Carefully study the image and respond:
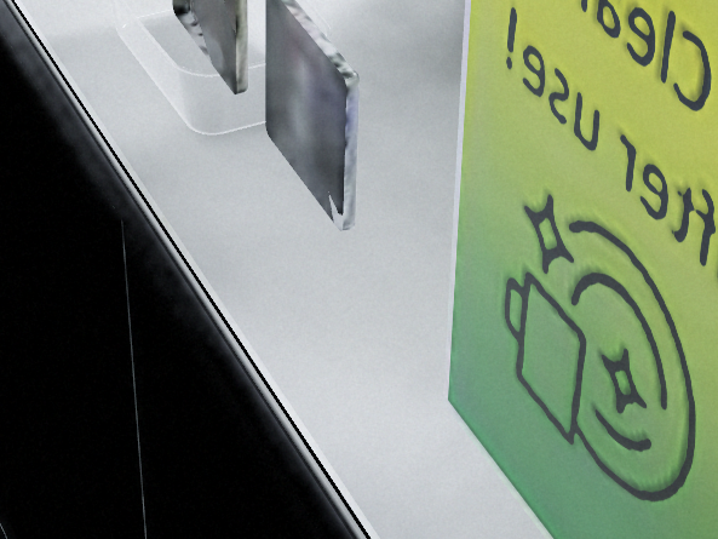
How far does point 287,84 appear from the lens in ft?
2.998

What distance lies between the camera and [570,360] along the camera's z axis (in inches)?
28.34

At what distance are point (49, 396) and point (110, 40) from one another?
0.398m

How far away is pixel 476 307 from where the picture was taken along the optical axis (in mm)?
785

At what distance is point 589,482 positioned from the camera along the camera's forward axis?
733mm

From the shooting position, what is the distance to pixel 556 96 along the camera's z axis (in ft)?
2.221

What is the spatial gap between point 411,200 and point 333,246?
0.065 metres

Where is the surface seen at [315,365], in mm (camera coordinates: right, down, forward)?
(-24, 52, 1081)

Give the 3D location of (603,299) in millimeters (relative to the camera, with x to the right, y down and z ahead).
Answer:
(84, 10, 684)

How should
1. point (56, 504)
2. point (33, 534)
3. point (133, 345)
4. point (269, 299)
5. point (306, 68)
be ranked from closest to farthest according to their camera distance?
1. point (306, 68)
2. point (269, 299)
3. point (133, 345)
4. point (56, 504)
5. point (33, 534)

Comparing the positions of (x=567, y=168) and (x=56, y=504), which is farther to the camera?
(x=56, y=504)

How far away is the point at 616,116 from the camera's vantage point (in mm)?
642

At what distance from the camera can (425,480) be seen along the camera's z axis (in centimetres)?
101.2

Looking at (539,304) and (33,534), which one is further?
(33,534)

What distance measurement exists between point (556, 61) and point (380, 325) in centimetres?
45.3

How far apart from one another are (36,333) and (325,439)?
2.048 feet

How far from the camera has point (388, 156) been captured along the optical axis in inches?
48.72

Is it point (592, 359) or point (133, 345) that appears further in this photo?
point (133, 345)

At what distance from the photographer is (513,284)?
29.43 inches

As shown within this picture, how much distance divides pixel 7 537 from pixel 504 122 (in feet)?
4.604

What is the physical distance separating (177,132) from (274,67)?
34.0cm

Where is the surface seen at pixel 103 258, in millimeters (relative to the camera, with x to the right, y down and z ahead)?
(-171, -7, 1334)

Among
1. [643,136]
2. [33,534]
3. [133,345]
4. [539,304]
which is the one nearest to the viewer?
[643,136]
